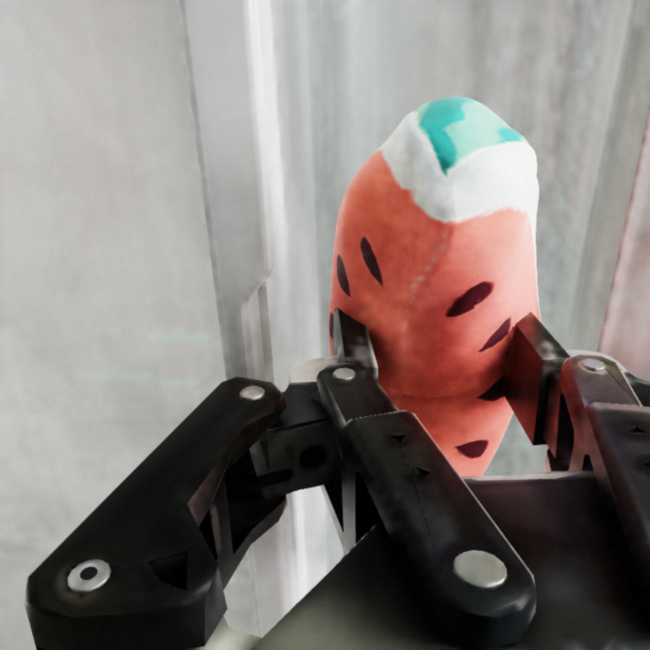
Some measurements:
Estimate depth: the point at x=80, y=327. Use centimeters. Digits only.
31.2
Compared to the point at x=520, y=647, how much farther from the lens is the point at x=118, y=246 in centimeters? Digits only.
21.6
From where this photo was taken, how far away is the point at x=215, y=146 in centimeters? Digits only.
14.3
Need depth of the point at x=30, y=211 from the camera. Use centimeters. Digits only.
28.4
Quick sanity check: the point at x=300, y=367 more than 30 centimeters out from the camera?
no
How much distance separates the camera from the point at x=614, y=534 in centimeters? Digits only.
8.7
